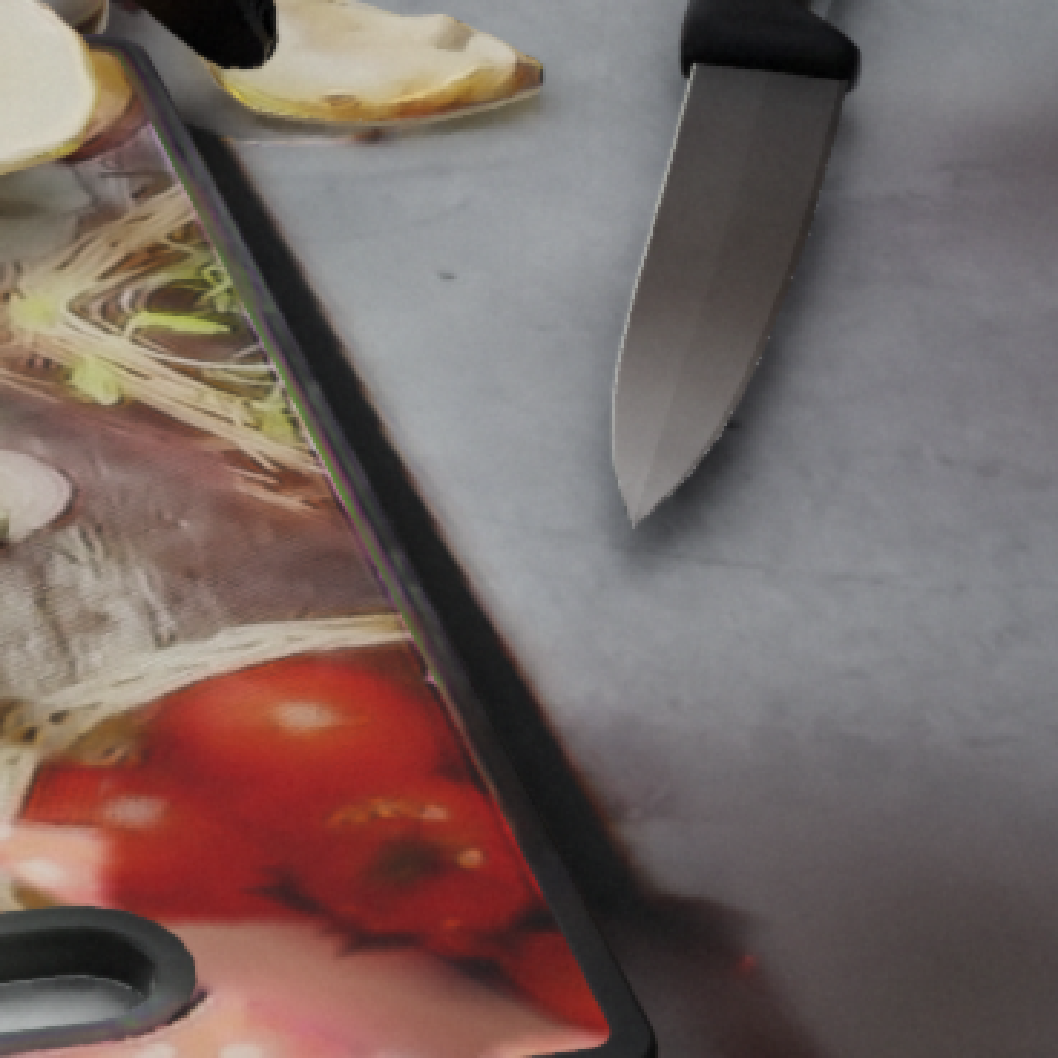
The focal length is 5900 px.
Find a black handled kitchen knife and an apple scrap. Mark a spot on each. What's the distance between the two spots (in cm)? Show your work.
Black handled kitchen knife: pixel (766, 211), depth: about 96.2 cm
Apple scrap: pixel (343, 58), depth: about 101.6 cm
Gap in the image plane: about 7.8 cm
Depth gap = 101.6 - 96.2 = 5.4 cm
Straight-line distance = sqrt(gap in the image plane^2 + depth gap^2) = sqrt(7.8^2 + 5.4^2) = 9.5 cm
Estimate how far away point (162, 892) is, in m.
0.772
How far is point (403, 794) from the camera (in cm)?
79.8
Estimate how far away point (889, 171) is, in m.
1.001
